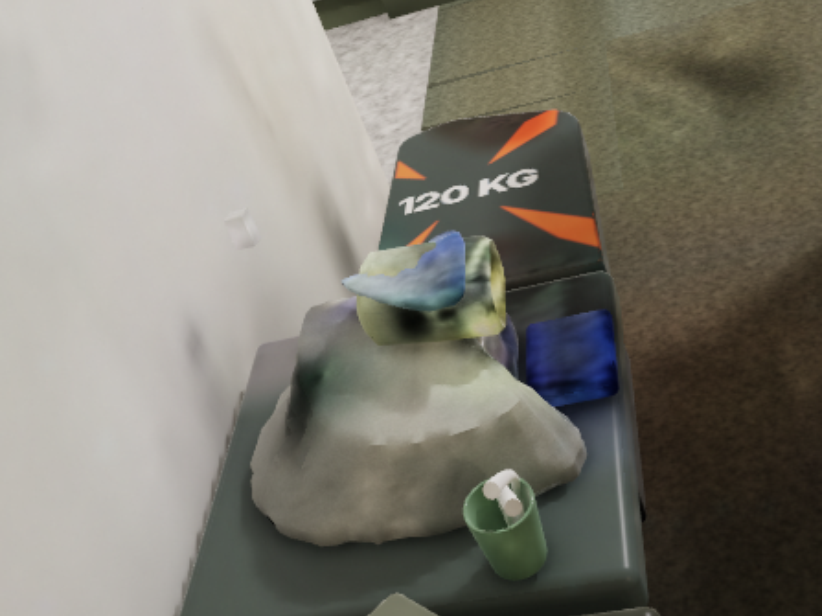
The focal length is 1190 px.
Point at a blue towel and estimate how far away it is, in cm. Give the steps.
Position in the image: (580, 344)
Endpoints: (525, 367), (615, 351)
Size in pixels = sqrt((615 - 525)^2 + (367 - 351)^2) = 91 px
True size ≈ 8.8 cm
Distance from the camera = focal length * true size / size in pixels = 1190 * 8.8 / 91 = 115.1 cm
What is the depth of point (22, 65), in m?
1.10
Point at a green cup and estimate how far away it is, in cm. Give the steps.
Position in the image: (486, 521)
Endpoints: (474, 537), (540, 521)
Size in pixels = sqrt((540 - 474)^2 + (537 - 521)^2) = 68 px
True size ≈ 5.4 cm
Distance from the camera = focal length * true size / size in pixels = 1190 * 5.4 / 68 = 94.5 cm
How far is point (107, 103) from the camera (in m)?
1.24
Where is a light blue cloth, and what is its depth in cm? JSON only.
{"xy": [436, 280], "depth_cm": 106.8}
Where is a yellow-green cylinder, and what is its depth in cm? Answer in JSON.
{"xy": [488, 269], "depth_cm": 107.6}
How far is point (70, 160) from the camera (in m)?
1.14
